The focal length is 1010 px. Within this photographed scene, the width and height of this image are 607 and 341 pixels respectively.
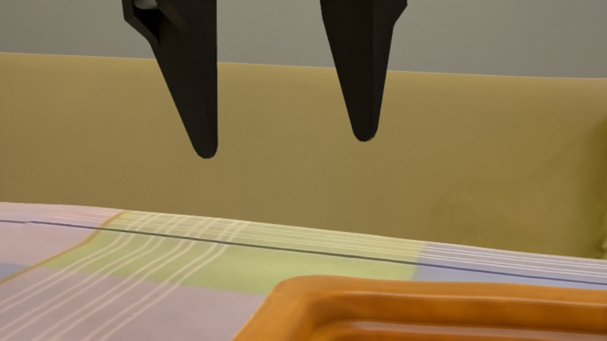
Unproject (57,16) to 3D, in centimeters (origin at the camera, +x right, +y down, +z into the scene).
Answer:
(-50.0, -31.3, 205.7)

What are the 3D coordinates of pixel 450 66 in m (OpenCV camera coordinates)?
(0.271, -0.192, 1.873)

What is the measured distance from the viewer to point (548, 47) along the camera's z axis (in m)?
1.824

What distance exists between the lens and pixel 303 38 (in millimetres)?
1935

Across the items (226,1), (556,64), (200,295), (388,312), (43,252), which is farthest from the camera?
(226,1)

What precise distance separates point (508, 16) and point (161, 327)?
155.1 cm

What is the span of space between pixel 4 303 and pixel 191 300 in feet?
0.243

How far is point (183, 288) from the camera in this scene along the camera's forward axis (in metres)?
0.429

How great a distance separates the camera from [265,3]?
6.375 feet

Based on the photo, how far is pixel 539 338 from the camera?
217mm

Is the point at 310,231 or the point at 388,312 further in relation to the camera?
the point at 310,231

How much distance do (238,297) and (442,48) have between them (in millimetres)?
1505

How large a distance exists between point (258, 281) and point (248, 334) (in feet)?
0.808

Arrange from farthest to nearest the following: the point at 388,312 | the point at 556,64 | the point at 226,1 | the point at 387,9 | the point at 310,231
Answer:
1. the point at 226,1
2. the point at 556,64
3. the point at 310,231
4. the point at 387,9
5. the point at 388,312

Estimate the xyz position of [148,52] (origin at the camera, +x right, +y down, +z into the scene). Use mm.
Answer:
(-308, -235, 2019)

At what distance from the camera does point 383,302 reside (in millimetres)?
225

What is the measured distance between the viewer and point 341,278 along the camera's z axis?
0.234 metres

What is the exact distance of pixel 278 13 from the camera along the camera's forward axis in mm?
1940

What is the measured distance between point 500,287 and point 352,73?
2.83 inches

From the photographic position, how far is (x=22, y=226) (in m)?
0.534

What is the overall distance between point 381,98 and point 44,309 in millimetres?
194

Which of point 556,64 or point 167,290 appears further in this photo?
point 556,64

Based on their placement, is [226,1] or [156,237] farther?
[226,1]
